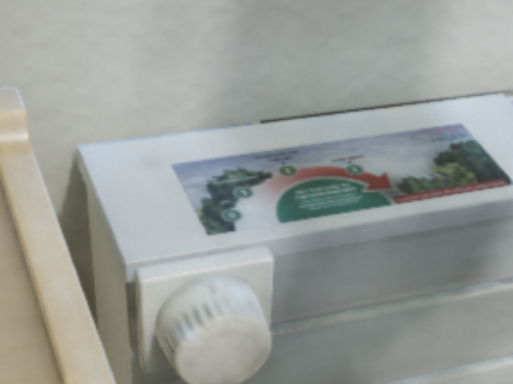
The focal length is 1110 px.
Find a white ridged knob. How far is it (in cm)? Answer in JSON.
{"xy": [208, 345], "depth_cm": 61.4}
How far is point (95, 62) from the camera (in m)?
0.67
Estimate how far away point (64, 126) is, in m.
0.69
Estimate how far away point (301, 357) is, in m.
0.72
